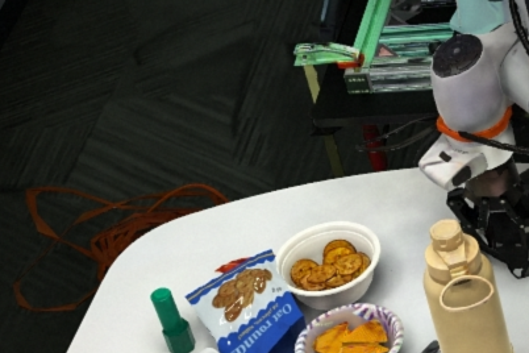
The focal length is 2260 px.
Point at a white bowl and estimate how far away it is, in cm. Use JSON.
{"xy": [352, 232], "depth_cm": 321.6}
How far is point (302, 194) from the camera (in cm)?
339.5
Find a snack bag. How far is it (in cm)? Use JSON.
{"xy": [248, 297], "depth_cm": 315.8}
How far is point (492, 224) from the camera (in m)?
3.214
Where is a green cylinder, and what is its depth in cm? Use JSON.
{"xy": [182, 343], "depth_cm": 317.4}
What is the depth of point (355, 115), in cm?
334.8
